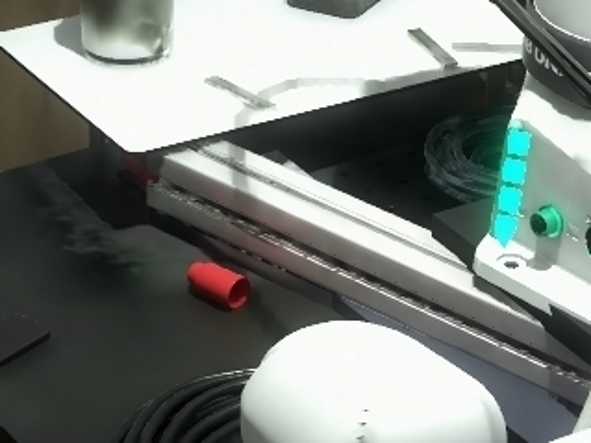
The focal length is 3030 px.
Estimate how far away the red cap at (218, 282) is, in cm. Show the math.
Physical size ~ 3.7 cm
Edges: (190, 268), (247, 297)
Apparent size = sqrt((247 - 190)**2 + (297 - 268)**2) = 64 px
Depth = focal length * physical size / apparent size = 3030 * 3.7 / 64 = 175.2 cm
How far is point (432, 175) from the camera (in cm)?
182.9
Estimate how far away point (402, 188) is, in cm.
182.3
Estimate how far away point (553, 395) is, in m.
1.623
